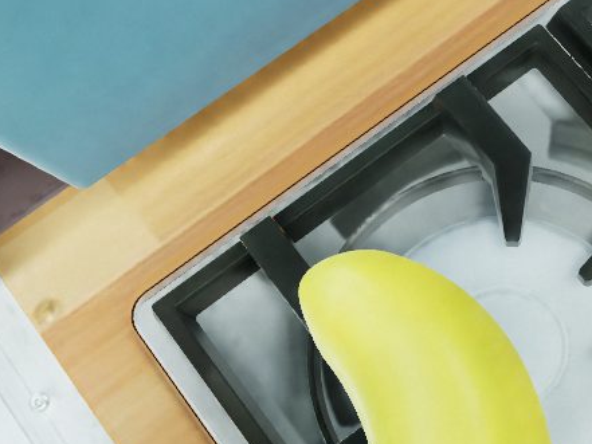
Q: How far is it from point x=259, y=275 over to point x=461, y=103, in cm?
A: About 7.4 centimeters apart.
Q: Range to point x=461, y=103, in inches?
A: It's roughly 10.1 inches from the lens.
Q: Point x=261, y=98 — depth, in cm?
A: Close to 30.7 centimeters.
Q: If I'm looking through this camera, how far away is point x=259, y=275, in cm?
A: Point x=259, y=275 sits about 27.4 centimeters away.
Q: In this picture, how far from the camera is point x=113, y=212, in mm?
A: It's roughly 305 millimeters from the lens.
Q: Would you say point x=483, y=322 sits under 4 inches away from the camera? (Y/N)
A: N
